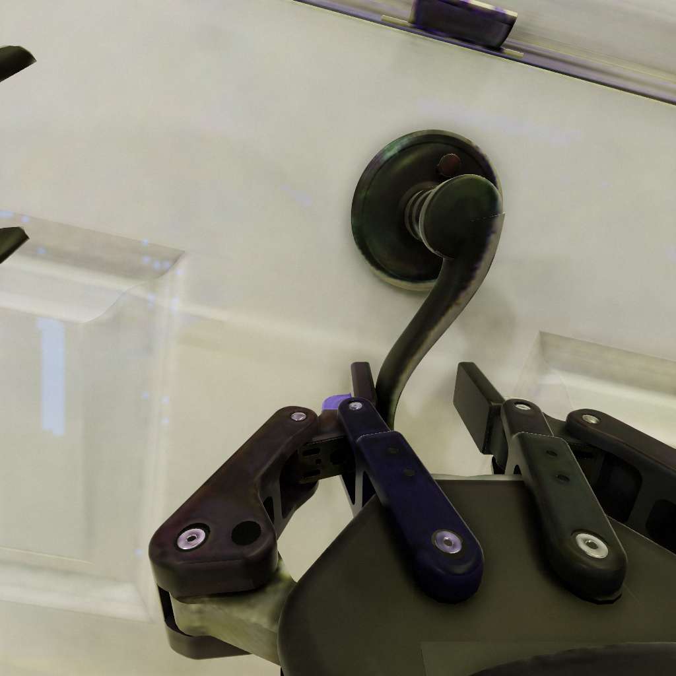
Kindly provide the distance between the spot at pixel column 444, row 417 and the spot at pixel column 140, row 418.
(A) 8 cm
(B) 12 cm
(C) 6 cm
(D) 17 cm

(D)

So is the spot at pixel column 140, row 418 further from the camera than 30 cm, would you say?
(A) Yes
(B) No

(B)

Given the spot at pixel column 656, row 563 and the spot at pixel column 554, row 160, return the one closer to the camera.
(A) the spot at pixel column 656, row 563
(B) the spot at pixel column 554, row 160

(A)

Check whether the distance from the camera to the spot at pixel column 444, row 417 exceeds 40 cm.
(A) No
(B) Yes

(A)

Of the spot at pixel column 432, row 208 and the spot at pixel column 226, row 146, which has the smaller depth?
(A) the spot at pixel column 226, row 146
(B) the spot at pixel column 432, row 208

(B)

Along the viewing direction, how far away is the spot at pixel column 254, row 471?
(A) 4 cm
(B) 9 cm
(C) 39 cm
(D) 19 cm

(B)

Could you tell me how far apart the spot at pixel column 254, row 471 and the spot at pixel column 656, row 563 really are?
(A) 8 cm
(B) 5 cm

(A)

